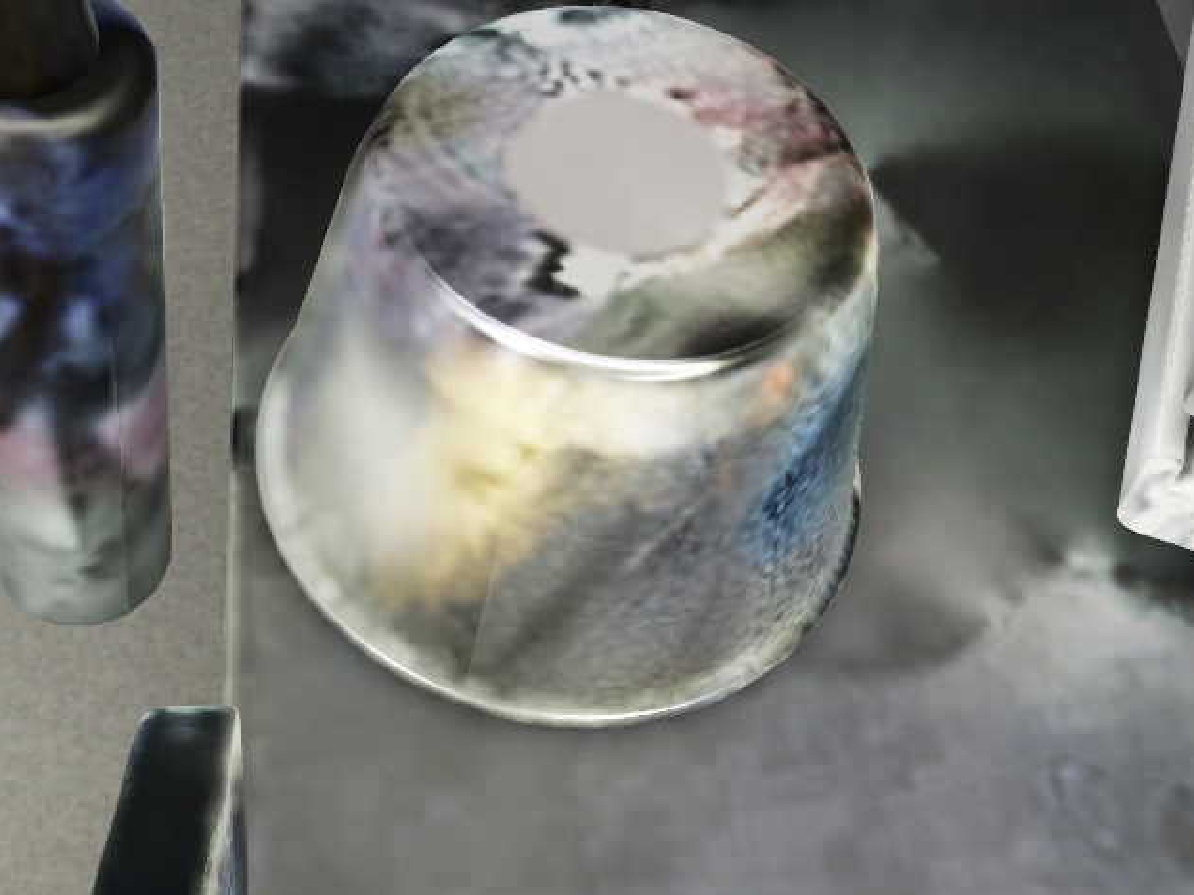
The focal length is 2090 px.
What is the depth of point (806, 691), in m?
0.26
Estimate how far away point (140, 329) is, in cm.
28.2
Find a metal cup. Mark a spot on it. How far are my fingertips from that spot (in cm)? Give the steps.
Where the fingertips would meet: at (782, 750), depth ≈ 17.0 cm
Metal cup: at (615, 415), depth ≈ 21.9 cm
Forward = object depth - fingertip depth = 21.9 - 17.0 = 4.9 cm
Right of the fingertips ≈ -0.7 cm
Down from the fingertips ≈ -2.5 cm
Distance = sqrt(forward^2 + right^2 + down^2) = sqrt(4.9^2 + (-0.7)^2 + (-2.5)^2) = 5.5 cm
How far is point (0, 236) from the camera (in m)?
0.26
